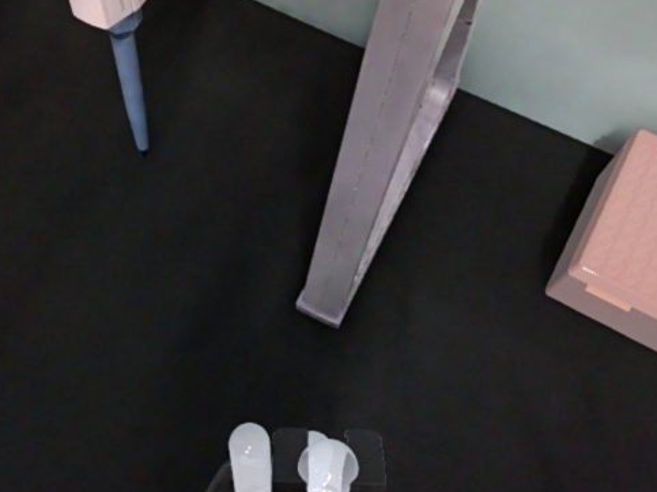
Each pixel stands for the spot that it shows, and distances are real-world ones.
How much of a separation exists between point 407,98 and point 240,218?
190mm

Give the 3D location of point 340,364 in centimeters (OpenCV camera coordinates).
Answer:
(0.6, 6.2, 39.2)

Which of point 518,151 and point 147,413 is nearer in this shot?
point 147,413

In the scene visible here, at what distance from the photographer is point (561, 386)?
394mm

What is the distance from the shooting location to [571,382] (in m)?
0.395

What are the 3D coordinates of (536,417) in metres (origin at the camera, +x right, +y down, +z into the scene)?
(0.106, 0.088, 0.388)

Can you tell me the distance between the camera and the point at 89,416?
37.7cm

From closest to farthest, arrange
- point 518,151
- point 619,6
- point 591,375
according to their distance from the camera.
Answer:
point 619,6 < point 591,375 < point 518,151

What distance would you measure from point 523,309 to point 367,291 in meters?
0.083

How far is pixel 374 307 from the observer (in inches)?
15.85

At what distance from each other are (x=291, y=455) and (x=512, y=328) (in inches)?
10.19

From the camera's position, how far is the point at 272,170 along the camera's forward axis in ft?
1.394

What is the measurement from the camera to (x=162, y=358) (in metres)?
0.388

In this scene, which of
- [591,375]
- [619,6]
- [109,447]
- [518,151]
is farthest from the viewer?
[518,151]

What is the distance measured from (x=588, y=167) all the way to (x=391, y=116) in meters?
0.222

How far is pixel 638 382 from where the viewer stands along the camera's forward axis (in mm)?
397

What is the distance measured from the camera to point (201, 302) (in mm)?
399

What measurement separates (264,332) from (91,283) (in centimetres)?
9.7

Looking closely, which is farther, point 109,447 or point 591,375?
point 591,375

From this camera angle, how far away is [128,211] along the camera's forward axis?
0.413 meters

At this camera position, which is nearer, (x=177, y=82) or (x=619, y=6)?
(x=619, y=6)

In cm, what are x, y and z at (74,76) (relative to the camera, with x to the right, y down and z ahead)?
(-15.1, -10.0, 43.8)

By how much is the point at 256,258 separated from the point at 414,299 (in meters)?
0.088
